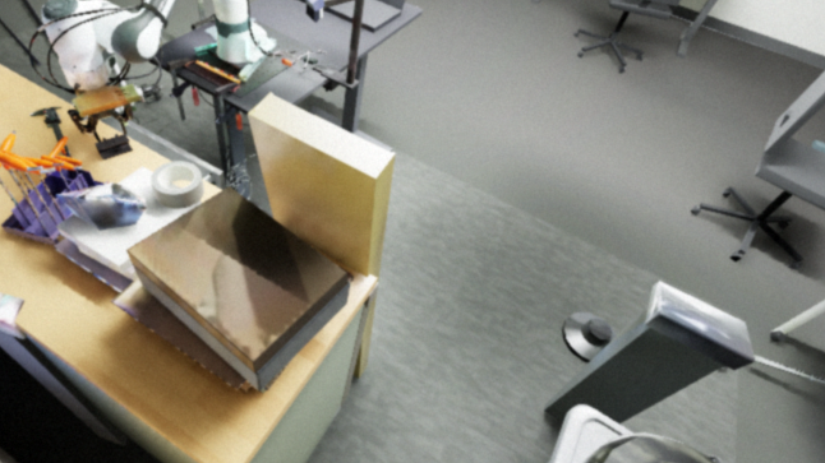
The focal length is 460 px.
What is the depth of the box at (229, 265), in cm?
87.4
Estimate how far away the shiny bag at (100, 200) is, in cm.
95.1
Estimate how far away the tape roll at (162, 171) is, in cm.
96.7
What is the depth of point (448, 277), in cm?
228.7
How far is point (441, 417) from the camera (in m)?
1.85
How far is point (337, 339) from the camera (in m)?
1.03
